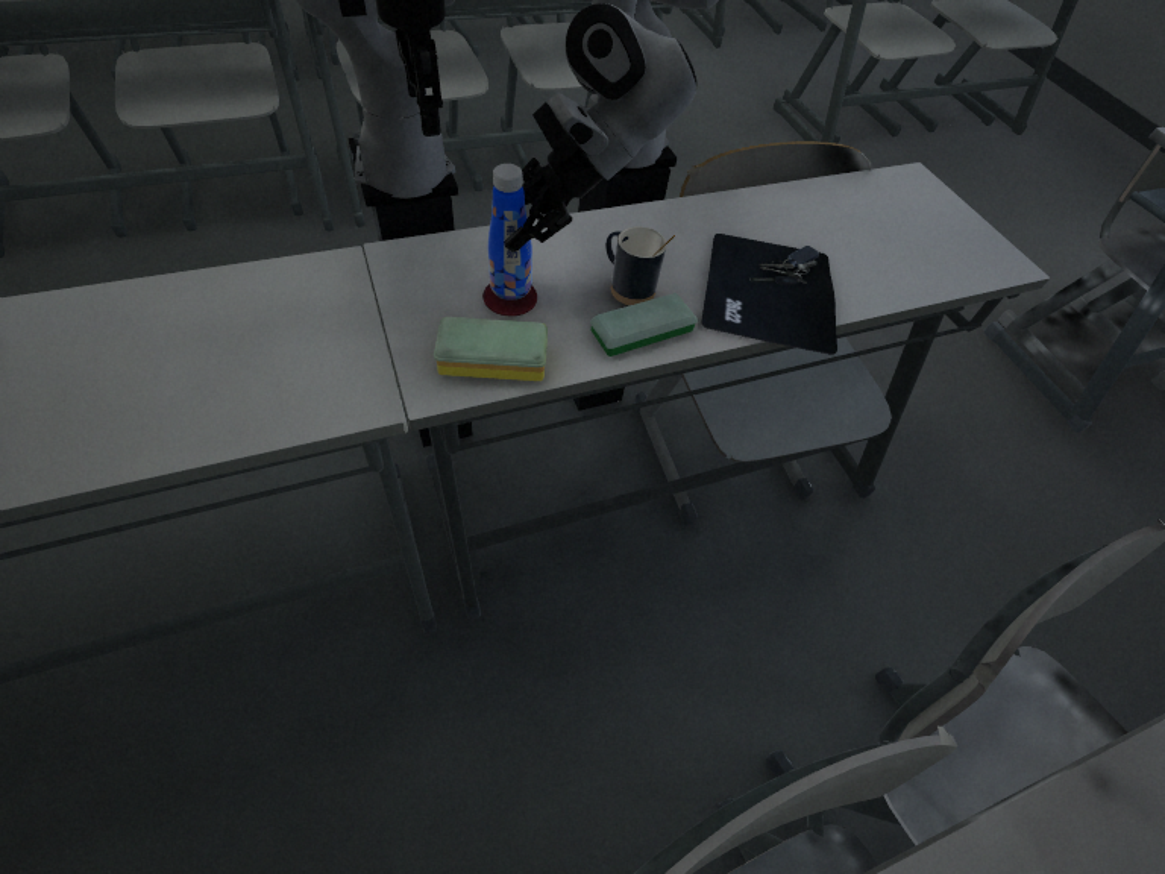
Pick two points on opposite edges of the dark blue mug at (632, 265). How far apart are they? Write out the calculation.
Physical size ≈ 8.1 cm
Edges: (613, 268), (662, 261)
Apparent size = sqrt((662 - 613)^2 + (268 - 261)^2) = 49 px
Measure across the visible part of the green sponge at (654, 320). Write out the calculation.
Physical size ≈ 15.9 cm
Edges: (596, 338), (690, 309)
Apparent size = sqrt((690 - 596)^2 + (338 - 309)^2) = 98 px
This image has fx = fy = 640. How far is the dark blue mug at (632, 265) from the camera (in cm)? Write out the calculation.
Distance = focal length * physical size / apparent size = 640 * 8.1 / 49 = 105.8 cm
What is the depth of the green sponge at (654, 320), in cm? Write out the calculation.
Distance = focal length * physical size / apparent size = 640 * 15.9 / 98 = 103.8 cm
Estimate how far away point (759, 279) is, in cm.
112.8
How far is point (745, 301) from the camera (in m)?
1.10
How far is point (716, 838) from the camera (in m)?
0.61
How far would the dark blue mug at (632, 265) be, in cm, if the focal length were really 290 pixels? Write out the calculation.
Distance = focal length * physical size / apparent size = 290 * 8.1 / 49 = 47.9 cm
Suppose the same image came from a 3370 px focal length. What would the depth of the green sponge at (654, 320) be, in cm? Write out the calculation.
Distance = focal length * physical size / apparent size = 3370 * 15.9 / 98 = 546.8 cm
